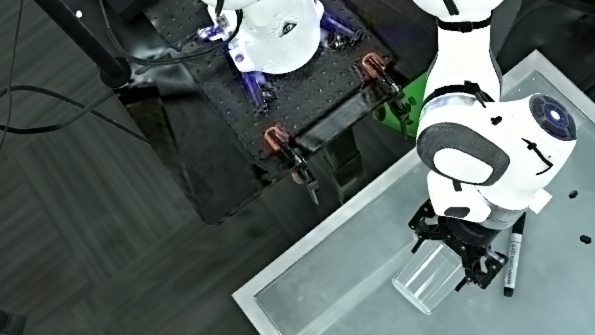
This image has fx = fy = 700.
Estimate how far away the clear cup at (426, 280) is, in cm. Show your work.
Real span ≈ 9.7 cm
Opposite edges: (409, 300), (451, 252)
Span in the image = √((451 - 409)² + (300 - 252)²) = 64 px
Distance = focal length × real span / span in the image = 700 × 9.7 / 64 = 106.1 cm
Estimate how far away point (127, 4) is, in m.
1.324
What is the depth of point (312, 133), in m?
1.234
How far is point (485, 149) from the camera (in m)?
0.821
